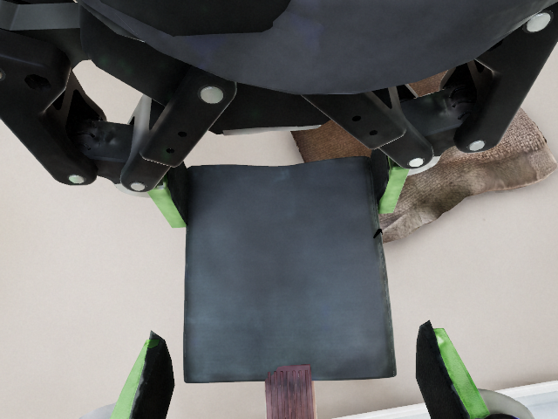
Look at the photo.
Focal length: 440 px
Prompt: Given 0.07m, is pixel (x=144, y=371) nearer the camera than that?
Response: No

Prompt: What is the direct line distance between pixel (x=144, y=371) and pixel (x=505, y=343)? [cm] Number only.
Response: 27.6

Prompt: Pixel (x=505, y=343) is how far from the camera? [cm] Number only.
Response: 31.2

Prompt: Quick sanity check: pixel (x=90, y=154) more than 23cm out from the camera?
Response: No

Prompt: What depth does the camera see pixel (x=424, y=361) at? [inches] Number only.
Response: 5.5

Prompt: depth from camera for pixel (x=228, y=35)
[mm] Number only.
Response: 68

